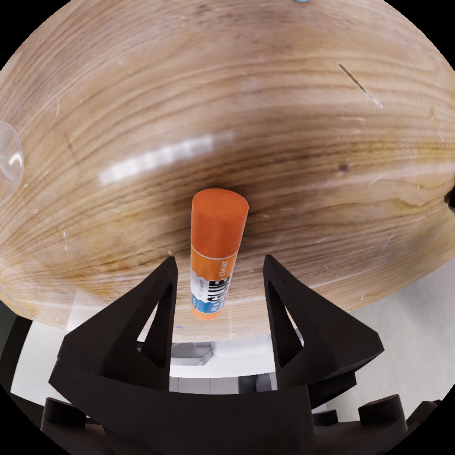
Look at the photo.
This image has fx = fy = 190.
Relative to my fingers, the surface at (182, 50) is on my left.
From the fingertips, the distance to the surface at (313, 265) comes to 8.3cm.
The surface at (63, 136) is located 12.3cm from the end effector's fingertips.
